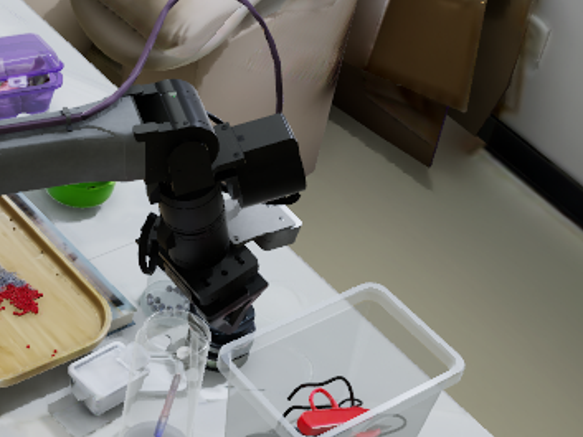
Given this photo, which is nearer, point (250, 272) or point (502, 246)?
point (250, 272)

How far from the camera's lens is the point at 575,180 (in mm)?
3469

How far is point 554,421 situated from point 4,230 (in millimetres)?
1360

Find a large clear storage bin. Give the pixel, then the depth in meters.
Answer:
(265, 385), 1.794 meters

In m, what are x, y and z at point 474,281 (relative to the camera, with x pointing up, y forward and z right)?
(-0.120, 3.276, 0.351)

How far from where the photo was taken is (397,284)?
10.591 ft

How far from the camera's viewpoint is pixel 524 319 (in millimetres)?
3218

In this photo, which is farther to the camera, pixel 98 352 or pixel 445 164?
pixel 445 164

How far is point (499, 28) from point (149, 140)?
86.38 inches

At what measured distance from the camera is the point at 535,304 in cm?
325.6

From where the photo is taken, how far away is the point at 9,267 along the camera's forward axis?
1933 millimetres

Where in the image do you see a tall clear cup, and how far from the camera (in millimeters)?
[172,383], 1686 millimeters

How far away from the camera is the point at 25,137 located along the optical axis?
53.51 inches

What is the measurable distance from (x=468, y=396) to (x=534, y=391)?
12.8 cm

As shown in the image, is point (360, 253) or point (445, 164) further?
point (445, 164)

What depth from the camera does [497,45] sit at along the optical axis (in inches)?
137.63

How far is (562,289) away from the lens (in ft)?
10.838

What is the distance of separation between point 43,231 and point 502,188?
168.3cm

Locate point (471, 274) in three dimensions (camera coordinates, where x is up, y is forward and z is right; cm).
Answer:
(-10.8, 328.9, 34.6)
